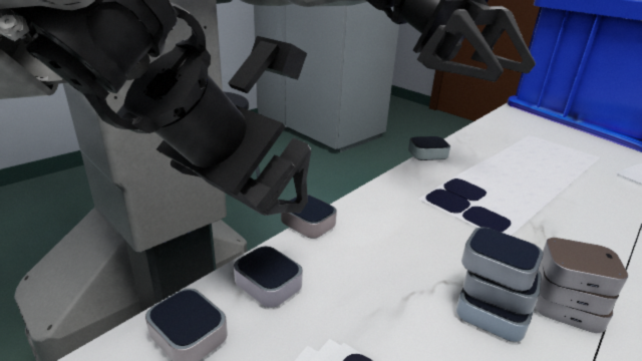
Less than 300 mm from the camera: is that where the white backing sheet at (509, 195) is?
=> No.
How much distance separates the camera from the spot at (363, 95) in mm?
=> The photo places the spot at (363, 95) at a depth of 2332 mm.
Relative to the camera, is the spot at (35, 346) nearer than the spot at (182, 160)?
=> No.
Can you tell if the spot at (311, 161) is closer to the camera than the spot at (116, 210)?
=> No.
